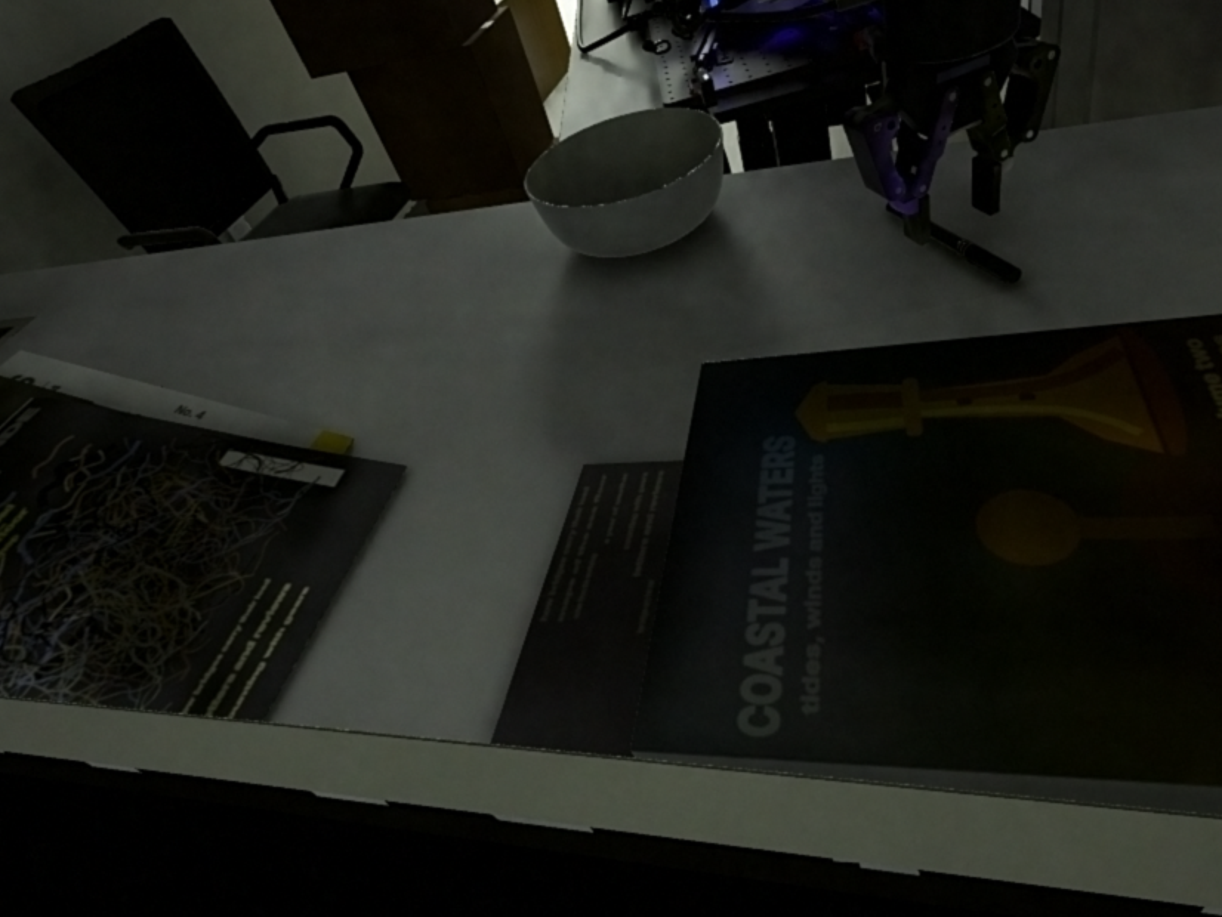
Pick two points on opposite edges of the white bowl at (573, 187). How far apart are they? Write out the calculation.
True span ≈ 15.3 cm
Edges: (540, 214), (723, 153)
Span in the image = √((723 - 540)² + (214 - 153)²) = 193 px
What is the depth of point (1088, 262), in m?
0.499
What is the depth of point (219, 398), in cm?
63.9
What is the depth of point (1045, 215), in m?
0.548
